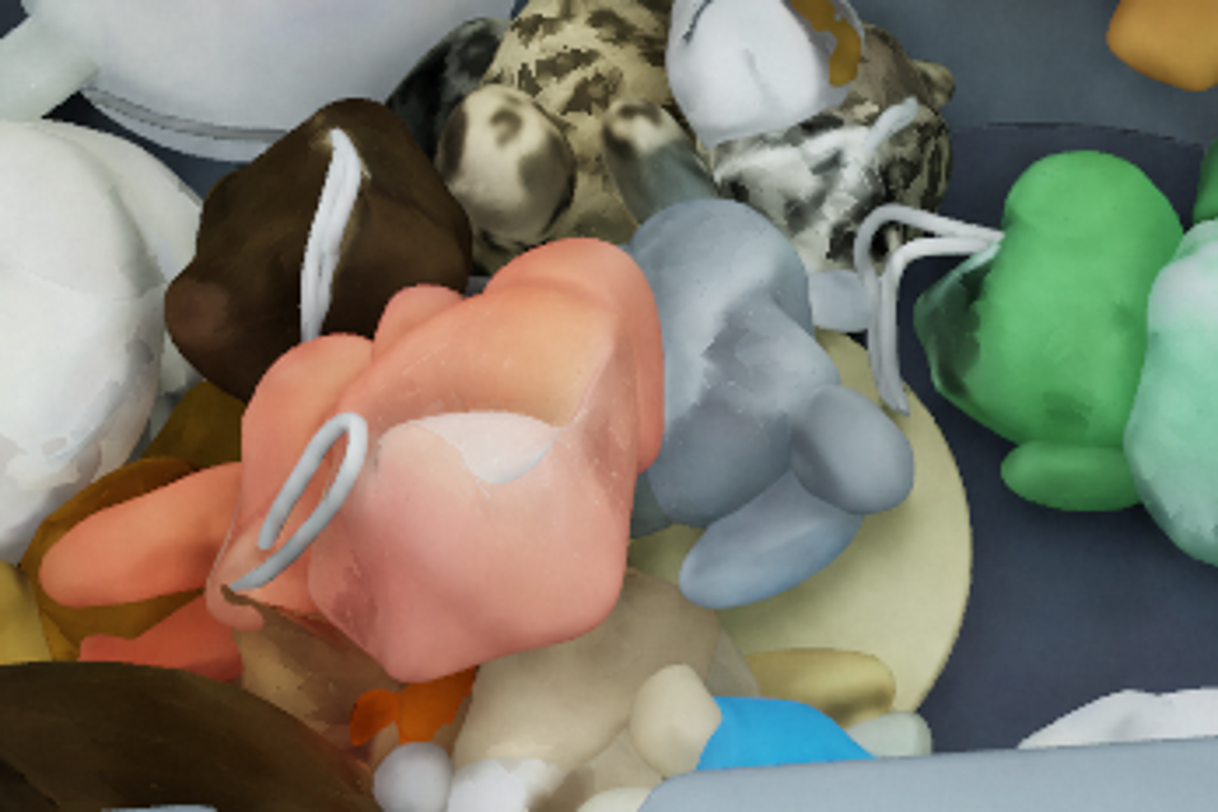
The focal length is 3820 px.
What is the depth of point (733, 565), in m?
0.457
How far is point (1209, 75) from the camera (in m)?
0.491
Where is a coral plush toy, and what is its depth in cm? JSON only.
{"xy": [491, 498], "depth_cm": 42.2}
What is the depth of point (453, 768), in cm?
45.2
